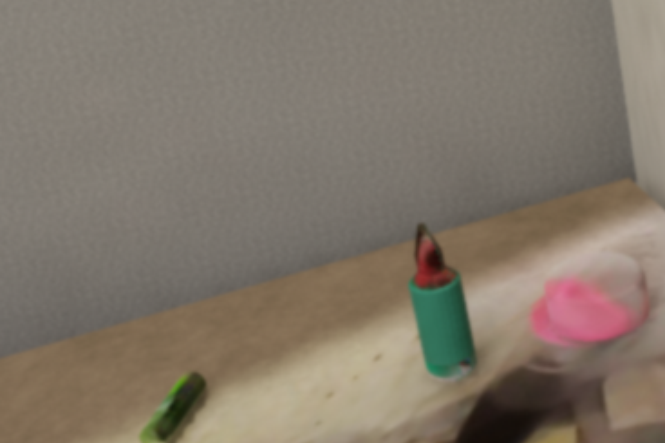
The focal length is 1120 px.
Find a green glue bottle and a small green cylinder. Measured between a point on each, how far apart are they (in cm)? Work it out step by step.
Green glue bottle: pixel (447, 306), depth ≈ 87.9 cm
Small green cylinder: pixel (158, 429), depth ≈ 91.4 cm
Offset in the image plane ≈ 25.5 cm
Depth offset = 91.4 − 87.9 = 3.5 cm
Straight-line distance = √(offset in the image plane² + depth offset²) = √(25.5² + 3.5²) = 25.7 cm
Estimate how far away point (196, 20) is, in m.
1.091
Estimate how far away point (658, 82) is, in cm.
107.9
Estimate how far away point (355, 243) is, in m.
1.210
